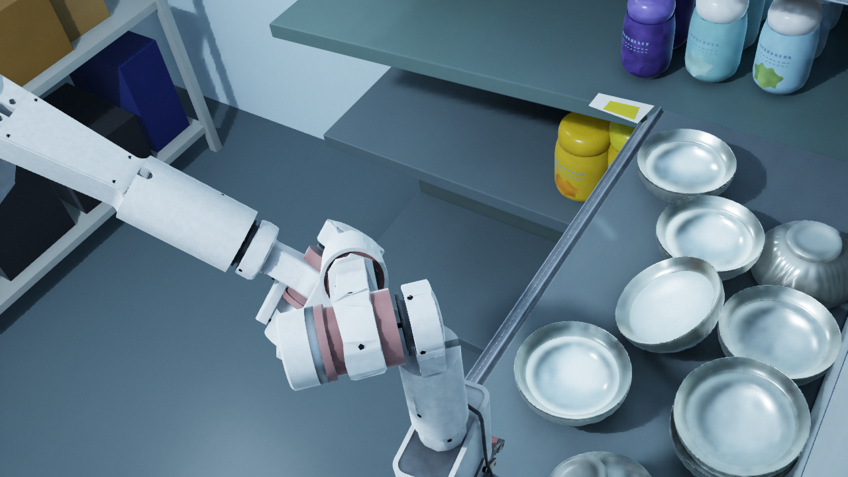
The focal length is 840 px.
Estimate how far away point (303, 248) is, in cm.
250.9
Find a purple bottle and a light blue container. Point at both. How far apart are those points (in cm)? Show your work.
Purple bottle: pixel (655, 50), depth ≈ 130.7 cm
Light blue container: pixel (711, 65), depth ≈ 129.9 cm
Gap across the image ≈ 8.8 cm
Depth gap = 130.7 - 129.9 = 0.8 cm
Total distance = √(gap across the image² + depth gap²) = √(8.8² + 0.8²) = 8.8 cm
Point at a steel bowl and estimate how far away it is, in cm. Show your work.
Location: (693, 223)
Opposite edges: (659, 215), (761, 253)
Size in pixels = √((761 - 659)² + (253 - 215)²) = 109 px
Physical size ≈ 11.7 cm
Depth = focal length · physical size / size in pixels = 840 · 11.7 / 109 = 90.2 cm
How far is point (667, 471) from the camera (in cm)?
81.6
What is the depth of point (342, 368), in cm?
48.2
